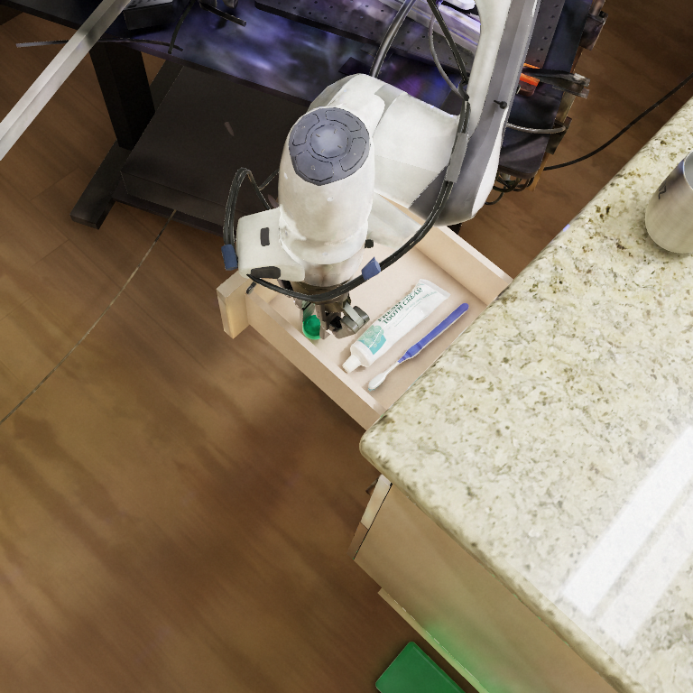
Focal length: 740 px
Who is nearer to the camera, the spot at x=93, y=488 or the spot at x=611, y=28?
spot at x=93, y=488

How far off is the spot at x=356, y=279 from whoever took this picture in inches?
29.3

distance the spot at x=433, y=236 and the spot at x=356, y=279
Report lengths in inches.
10.5

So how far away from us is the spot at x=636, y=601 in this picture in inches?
28.0

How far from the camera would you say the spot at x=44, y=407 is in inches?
63.2

